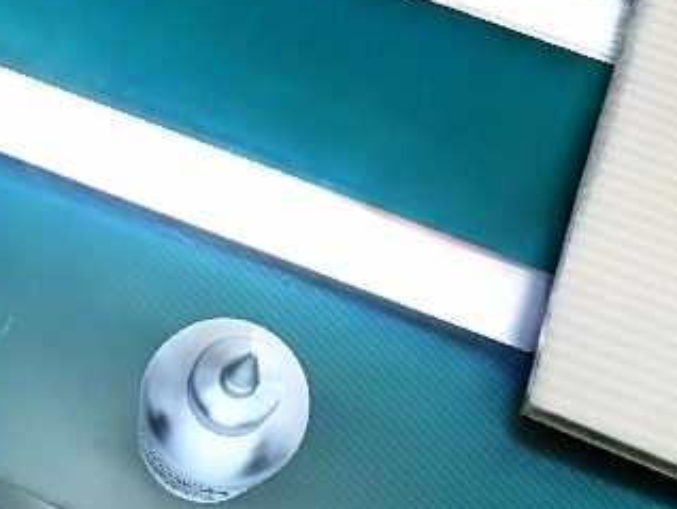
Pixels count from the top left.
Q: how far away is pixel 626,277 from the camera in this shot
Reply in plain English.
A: Maybe 400 millimeters.
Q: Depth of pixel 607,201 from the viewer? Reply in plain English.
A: Approximately 411 millimeters.
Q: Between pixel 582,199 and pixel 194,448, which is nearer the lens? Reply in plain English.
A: That's pixel 194,448.
